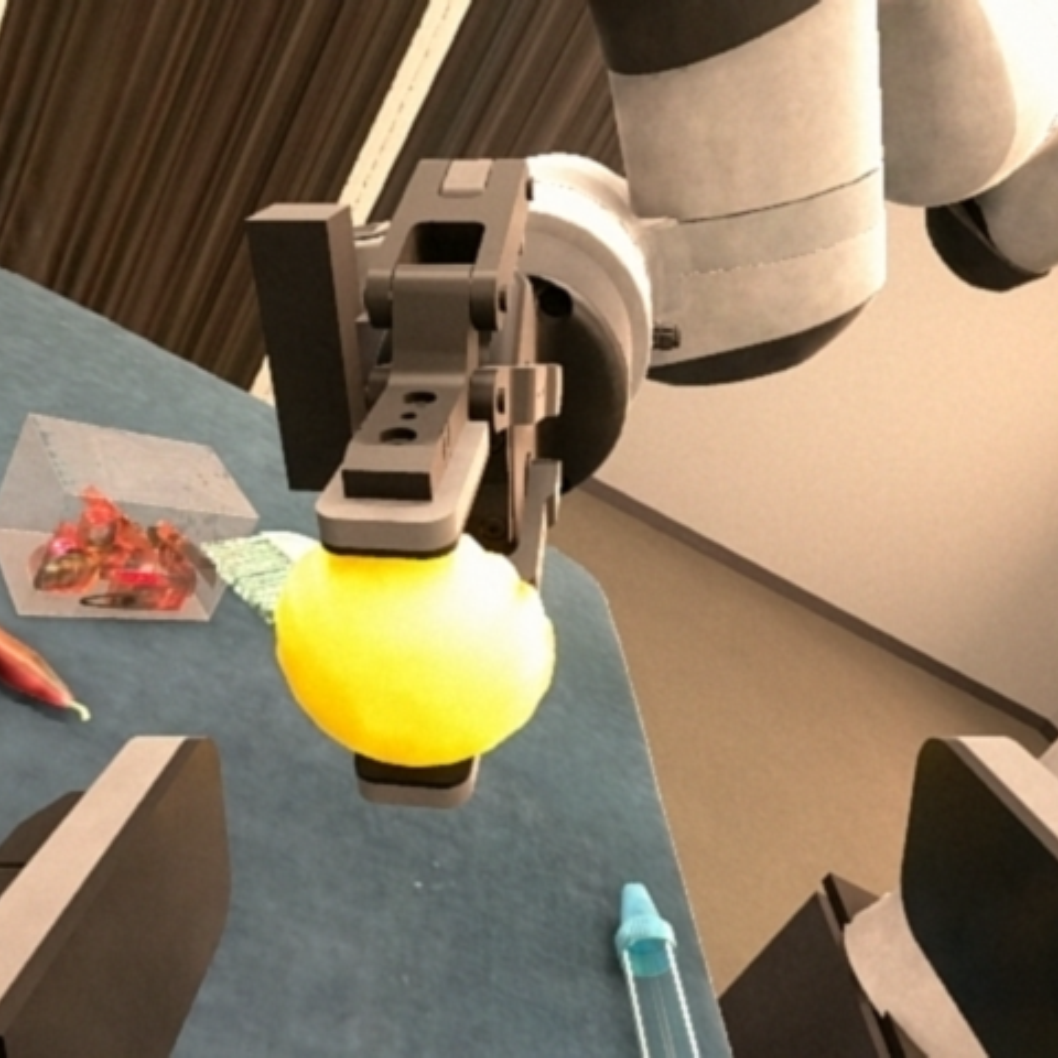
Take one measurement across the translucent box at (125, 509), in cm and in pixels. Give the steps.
Actual size ~ 10.8 cm
Edge pixels: (105, 617), (139, 434)
Size in the image = sqrt((139 - 105)**2 + (617 - 434)**2) = 186 px
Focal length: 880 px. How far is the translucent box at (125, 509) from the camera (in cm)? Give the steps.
Distance = focal length * actual size / size in the image = 880 * 10.8 / 186 = 51.1 cm
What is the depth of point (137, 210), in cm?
101.5
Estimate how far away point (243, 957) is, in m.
0.36
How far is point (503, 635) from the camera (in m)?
0.14
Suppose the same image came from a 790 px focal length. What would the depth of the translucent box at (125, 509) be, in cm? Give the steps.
Distance = focal length * actual size / size in the image = 790 * 10.8 / 186 = 45.9 cm
